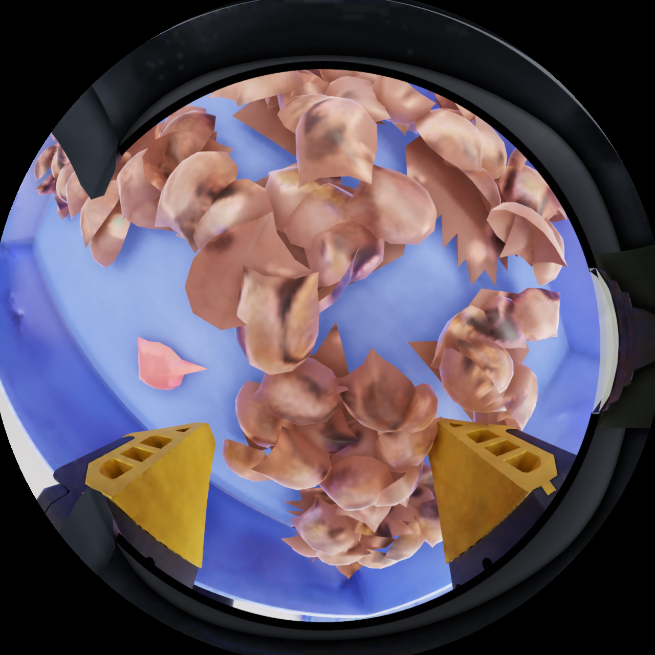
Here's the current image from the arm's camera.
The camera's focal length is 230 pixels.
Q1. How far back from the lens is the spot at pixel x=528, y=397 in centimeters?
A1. 7.7 cm

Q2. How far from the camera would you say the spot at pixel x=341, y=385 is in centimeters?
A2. 8.2 cm

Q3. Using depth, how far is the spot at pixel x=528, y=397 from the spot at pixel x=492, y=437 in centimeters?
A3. 3.7 cm

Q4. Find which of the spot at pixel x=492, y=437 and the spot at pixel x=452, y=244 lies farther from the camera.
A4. the spot at pixel x=452, y=244

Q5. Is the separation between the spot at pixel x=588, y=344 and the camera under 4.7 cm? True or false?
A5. false

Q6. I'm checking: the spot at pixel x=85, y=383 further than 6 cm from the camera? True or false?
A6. true

